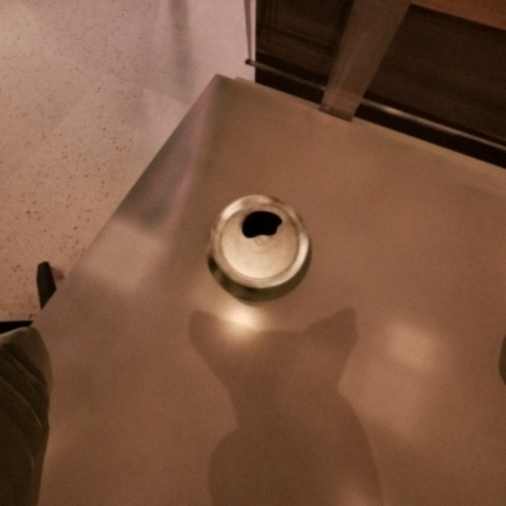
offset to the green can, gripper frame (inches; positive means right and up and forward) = -0.2, 0.7, 1.6
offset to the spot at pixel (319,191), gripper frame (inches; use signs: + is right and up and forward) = 2.8, 2.1, 7.7
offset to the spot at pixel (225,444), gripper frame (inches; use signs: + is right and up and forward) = -1.4, -6.6, 2.7
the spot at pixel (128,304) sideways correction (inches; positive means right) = -5.5
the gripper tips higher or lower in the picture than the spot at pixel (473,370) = higher
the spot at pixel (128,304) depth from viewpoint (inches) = 8.7
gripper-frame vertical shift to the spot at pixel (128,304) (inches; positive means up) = -2.5
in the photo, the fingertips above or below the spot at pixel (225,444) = above
